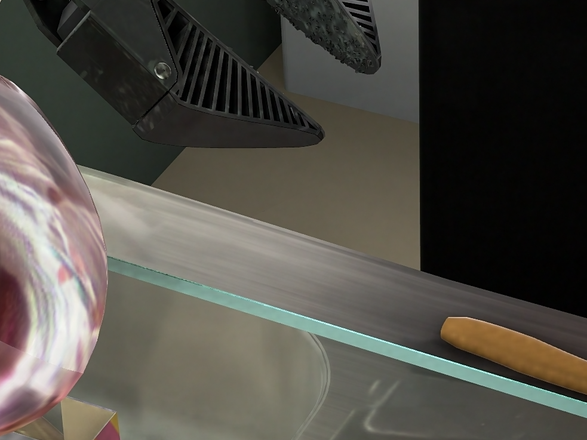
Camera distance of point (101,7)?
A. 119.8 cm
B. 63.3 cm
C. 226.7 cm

B. 63.3 cm

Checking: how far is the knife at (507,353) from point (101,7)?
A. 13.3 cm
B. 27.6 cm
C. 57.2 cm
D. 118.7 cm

C. 57.2 cm

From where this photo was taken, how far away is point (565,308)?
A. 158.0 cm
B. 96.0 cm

A. 158.0 cm

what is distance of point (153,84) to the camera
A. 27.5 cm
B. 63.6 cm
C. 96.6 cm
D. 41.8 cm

B. 63.6 cm

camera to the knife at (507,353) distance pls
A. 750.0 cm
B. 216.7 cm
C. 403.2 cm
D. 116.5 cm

D. 116.5 cm

